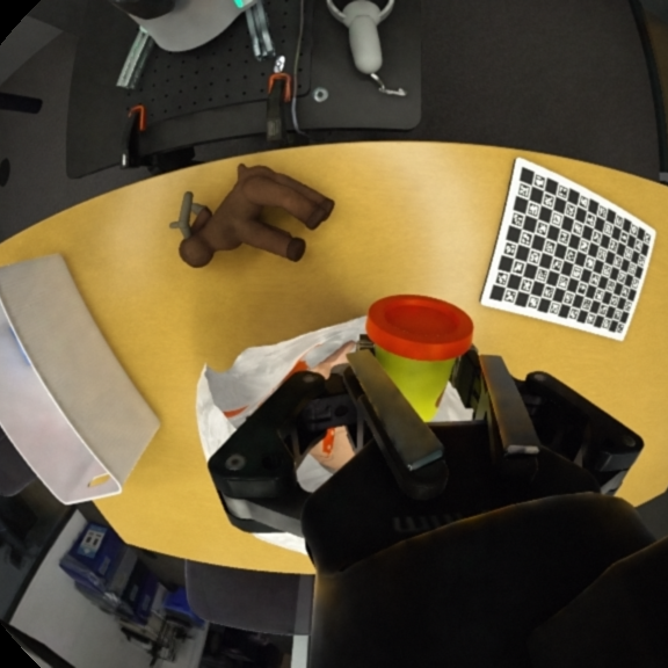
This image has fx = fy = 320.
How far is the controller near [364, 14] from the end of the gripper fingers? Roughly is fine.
approx 43 cm

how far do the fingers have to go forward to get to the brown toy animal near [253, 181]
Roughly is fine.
That'd be 18 cm.

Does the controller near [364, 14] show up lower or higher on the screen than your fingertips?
In the image, the controller near [364, 14] appears higher than the fingertips.

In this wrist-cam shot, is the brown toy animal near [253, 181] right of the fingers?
no

